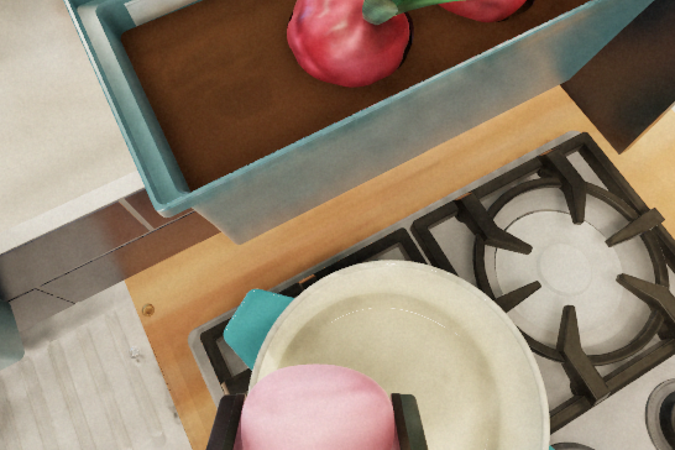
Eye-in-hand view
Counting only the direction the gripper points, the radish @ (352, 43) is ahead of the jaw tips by 78mm.
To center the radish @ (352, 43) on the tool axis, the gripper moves 12mm right and 106mm up.
